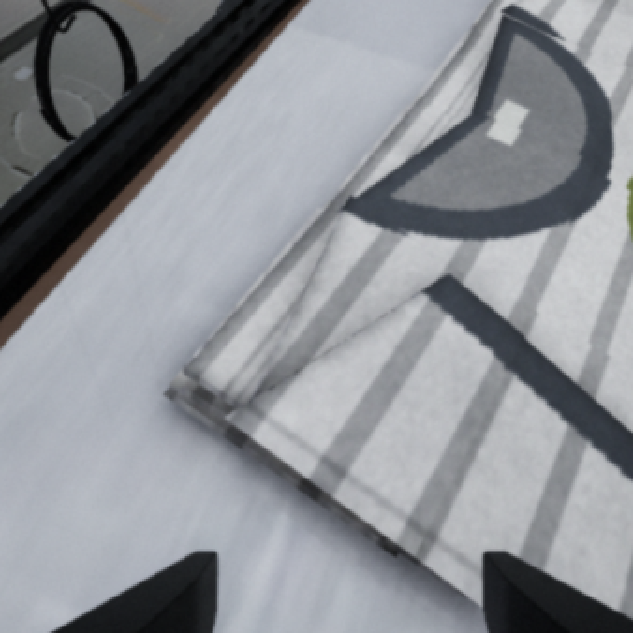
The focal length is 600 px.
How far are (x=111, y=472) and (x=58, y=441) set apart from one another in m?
0.02

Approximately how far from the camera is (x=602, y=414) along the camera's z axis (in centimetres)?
18.3

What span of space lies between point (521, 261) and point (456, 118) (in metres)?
0.08

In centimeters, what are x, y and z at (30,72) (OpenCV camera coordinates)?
(-70.8, -60.9, 144.7)

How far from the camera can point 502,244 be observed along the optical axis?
0.704 ft

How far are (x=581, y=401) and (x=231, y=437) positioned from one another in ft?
0.34

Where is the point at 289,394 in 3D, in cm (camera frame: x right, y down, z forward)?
(-0.7, 2.0, 17.3)

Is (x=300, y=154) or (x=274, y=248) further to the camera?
(x=300, y=154)

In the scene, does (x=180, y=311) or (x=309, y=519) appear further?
(x=180, y=311)

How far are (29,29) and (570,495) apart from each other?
1807 mm

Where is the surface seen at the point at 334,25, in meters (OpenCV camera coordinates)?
(0.010, -0.165, 0.319)

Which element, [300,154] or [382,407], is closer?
[382,407]

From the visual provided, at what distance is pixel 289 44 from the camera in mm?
305

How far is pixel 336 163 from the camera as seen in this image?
25.7 centimetres

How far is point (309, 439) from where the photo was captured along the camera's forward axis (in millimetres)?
167

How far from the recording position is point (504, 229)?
219mm

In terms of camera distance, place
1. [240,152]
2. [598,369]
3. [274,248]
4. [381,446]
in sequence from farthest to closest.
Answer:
1. [240,152]
2. [274,248]
3. [598,369]
4. [381,446]

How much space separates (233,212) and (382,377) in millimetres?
98

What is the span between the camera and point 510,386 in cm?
18.3

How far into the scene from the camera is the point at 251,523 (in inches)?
6.97

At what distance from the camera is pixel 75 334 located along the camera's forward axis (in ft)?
0.67

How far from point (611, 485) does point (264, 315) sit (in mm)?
111

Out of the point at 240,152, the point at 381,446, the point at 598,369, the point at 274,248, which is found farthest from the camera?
the point at 240,152
